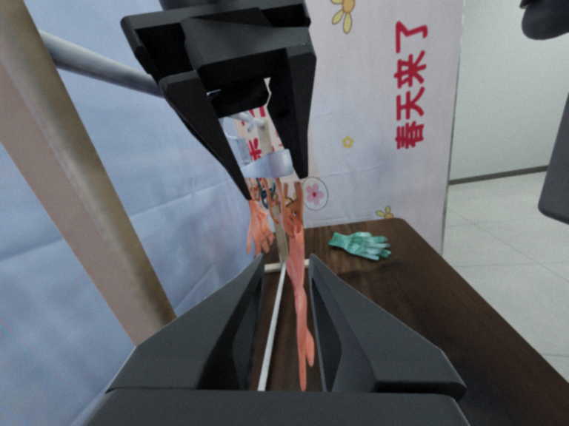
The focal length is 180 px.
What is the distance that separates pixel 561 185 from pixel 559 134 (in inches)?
2.77

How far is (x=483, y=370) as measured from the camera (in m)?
0.278

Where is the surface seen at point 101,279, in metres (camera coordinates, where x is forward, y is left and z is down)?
(0.097, 0.099, 0.036)

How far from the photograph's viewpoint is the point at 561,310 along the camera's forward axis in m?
0.943

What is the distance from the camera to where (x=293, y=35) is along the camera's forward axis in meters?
0.105

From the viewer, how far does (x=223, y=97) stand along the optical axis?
0.139m

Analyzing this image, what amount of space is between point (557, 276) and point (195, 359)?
6.722 ft

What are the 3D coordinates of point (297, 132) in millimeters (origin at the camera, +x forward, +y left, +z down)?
(124, -9, -56)

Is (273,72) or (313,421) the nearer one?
(313,421)

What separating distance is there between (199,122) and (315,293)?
0.115 m

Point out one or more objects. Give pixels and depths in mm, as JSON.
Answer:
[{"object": "green glove", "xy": [360, 248], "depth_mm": 598}, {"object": "white plastic hanger", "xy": [284, 164], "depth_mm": 126}, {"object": "orange glove", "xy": [293, 259], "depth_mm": 174}, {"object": "wooden drying rack", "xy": [92, 238], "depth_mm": 86}]

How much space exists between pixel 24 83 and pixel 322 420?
133 millimetres

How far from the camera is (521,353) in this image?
0.285 m

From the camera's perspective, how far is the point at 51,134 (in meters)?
0.069

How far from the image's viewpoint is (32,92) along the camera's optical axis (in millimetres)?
65

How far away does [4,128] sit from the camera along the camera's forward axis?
7.0 cm

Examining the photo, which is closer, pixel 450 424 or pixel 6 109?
pixel 450 424

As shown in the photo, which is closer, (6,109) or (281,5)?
(6,109)
